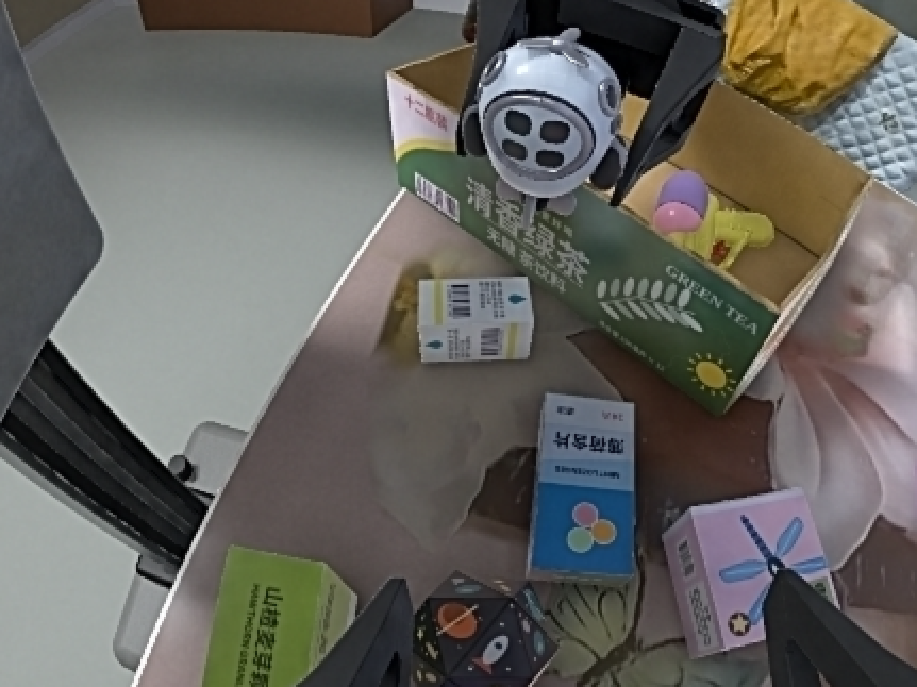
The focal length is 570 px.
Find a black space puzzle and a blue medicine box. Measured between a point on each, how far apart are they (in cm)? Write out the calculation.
Black space puzzle: pixel (481, 622), depth ≈ 21.0 cm
Blue medicine box: pixel (596, 443), depth ≈ 29.9 cm
Offset across the image ≈ 8.1 cm
Depth offset = 29.9 - 21.0 = 8.9 cm
Total distance = √(offset across the image² + depth offset²) = √(8.1² + 8.9²) = 12.0 cm
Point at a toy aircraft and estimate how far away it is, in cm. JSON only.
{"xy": [545, 96], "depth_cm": 15.8}
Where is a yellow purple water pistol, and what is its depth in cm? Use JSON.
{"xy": [686, 200], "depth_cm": 39.6}
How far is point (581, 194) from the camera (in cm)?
29.9
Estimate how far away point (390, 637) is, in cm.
9.4
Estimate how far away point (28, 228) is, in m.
0.215
